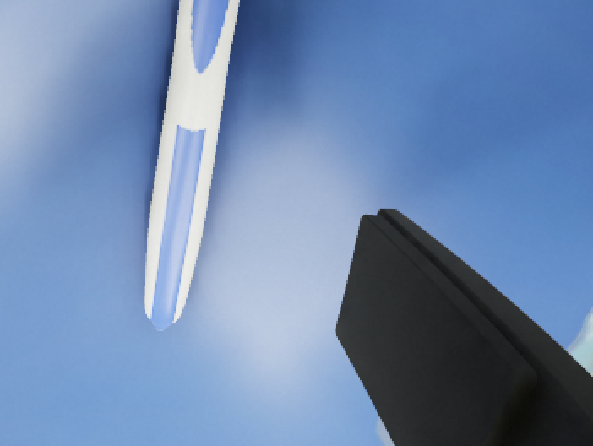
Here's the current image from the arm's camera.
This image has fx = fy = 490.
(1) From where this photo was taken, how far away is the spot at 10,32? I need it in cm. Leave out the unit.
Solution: 9
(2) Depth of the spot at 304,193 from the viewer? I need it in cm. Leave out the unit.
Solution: 12
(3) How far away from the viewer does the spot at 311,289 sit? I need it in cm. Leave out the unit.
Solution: 13
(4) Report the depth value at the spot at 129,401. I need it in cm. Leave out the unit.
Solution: 14
